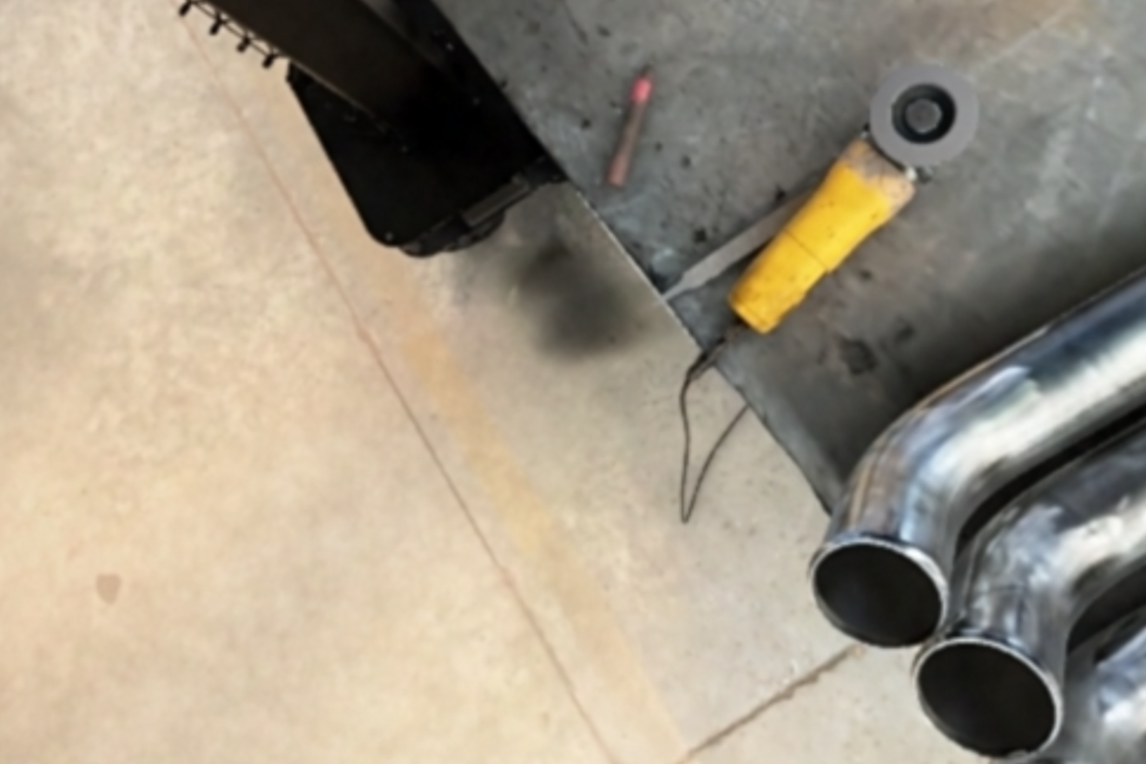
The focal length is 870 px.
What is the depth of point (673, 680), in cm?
174.2
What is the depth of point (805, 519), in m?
1.74
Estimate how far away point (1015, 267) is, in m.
0.84
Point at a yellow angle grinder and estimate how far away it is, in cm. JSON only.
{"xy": [852, 196], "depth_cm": 79.7}
